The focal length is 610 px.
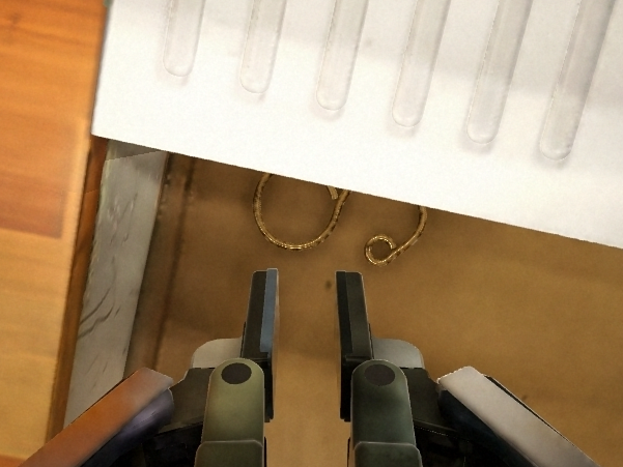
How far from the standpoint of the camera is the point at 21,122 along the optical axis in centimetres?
14.3

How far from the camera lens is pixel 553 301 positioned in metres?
0.25

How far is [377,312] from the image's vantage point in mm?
253

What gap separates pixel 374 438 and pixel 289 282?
0.459 feet

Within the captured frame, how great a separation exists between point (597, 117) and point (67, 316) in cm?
13.8

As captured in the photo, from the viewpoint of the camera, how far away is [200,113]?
143 millimetres

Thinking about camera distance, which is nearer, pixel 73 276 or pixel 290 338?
pixel 73 276

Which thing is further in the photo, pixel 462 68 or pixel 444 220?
pixel 444 220

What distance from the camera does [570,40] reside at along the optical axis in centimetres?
14.1

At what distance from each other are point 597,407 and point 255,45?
207mm

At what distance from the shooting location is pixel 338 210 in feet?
0.82

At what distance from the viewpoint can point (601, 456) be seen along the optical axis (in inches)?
9.98

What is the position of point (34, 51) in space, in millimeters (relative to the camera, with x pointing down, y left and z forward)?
(-42, 64, 140)

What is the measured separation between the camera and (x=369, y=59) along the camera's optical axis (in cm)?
14.1

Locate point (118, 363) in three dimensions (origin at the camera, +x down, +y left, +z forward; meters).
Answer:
(0.048, 0.071, 0.224)

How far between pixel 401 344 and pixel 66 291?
0.08 meters

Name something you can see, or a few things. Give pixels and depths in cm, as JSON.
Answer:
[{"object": "gold wire hook", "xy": [339, 206], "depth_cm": 25.0}]

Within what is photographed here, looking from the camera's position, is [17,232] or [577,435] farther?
[577,435]
